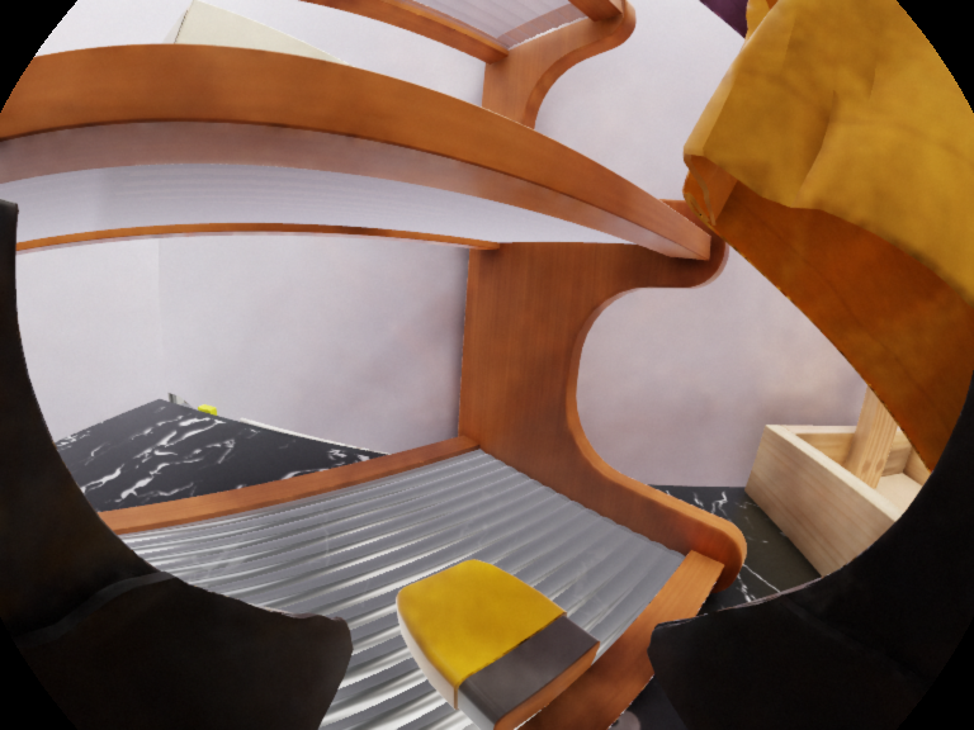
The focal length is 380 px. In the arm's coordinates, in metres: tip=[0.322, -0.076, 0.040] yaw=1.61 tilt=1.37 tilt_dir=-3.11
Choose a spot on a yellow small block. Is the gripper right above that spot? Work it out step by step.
Yellow small block: at (488, 630)
Where the gripper would land: (501, 644)
Gap right in the image ~ -0.003 m
Gap up in the image ~ 0.005 m
Image right, in the arm's axes = (cos(yaw), sin(yaw)) = (cos(1.61), sin(1.61)) = (-0.039, 0.999)
Image up, in the arm's axes = (-sin(yaw), cos(yaw)) = (-0.999, -0.039)
Move = gap right * image right + gap up * image up = -0.003 * (-0.039, 0.999) + 0.005 * (-0.999, -0.039) = (-0.005, -0.003) m
Target = tip + move = (0.322, -0.076) + (-0.005, -0.003) = (0.317, -0.079) m
Distance to move = sqrt((-0.005)**2 + (-0.003)**2) = 0.006 m
Lined up (within 0.02 m)? 0.006 < 0.02, so yes
